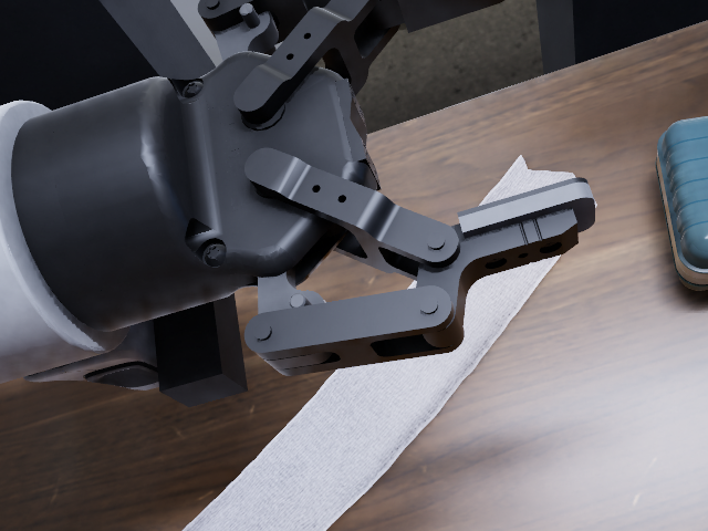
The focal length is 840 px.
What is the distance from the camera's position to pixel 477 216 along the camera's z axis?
0.771 ft

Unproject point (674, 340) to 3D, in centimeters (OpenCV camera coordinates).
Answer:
(14.7, 3.4, 38.2)

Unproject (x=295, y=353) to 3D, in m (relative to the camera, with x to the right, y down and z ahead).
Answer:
(-0.016, 0.025, 0.237)

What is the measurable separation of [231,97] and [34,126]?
0.200 feet

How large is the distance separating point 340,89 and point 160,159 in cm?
6.1

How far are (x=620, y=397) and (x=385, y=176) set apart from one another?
0.554 feet

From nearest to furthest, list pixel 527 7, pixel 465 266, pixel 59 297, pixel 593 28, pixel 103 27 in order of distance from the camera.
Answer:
pixel 465 266, pixel 59 297, pixel 103 27, pixel 593 28, pixel 527 7

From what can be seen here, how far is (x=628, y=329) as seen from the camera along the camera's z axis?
1.278ft

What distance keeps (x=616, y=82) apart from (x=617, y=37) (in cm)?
40.9

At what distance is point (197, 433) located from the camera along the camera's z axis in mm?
427

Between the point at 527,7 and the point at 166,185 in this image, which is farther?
the point at 527,7

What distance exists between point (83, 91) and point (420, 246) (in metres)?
0.563

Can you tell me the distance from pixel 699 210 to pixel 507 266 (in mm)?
152

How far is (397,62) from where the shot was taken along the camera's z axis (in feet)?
5.118

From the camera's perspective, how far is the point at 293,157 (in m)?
0.249

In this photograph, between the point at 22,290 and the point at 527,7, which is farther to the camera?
the point at 527,7

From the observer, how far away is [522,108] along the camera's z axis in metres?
0.450

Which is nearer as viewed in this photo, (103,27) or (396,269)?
(396,269)

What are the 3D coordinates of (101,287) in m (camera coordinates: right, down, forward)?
(-0.076, 0.006, 0.254)

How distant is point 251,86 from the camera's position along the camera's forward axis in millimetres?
263

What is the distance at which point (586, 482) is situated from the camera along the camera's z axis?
0.368 meters

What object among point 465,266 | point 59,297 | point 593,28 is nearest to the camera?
point 465,266

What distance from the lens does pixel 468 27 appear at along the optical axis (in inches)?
60.97
